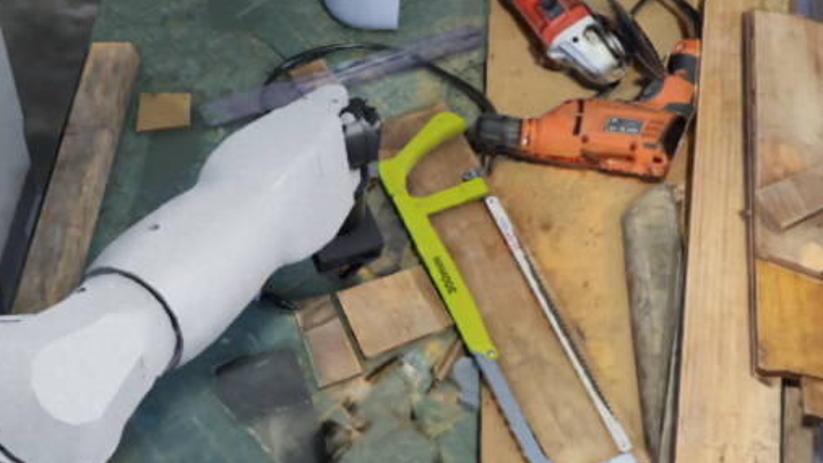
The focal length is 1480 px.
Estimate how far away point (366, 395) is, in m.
1.460
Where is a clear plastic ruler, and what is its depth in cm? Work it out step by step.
Location: (427, 52)
Edges: (203, 117), (480, 34)
Apparent size = sqrt((480 - 203)**2 + (117 - 34)**2) = 289 px
Actual size ~ 33.3 cm
Distance from the camera = focal length * actual size / apparent size = 1480 * 33.3 / 289 = 170.5 cm
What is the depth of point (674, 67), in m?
1.662
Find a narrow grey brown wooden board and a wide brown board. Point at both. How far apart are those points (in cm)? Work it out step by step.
Narrow grey brown wooden board: pixel (70, 246), depth ~ 148.0 cm
Wide brown board: pixel (478, 255), depth ~ 154.7 cm
Gap across the image ~ 40.7 cm
Depth gap = 154.7 - 148.0 = 6.7 cm
Total distance = sqrt(gap across the image**2 + depth gap**2) = sqrt(40.7**2 + 6.7**2) = 41.2 cm
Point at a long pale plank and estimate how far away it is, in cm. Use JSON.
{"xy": [711, 431], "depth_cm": 138.8}
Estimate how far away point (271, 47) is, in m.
1.675
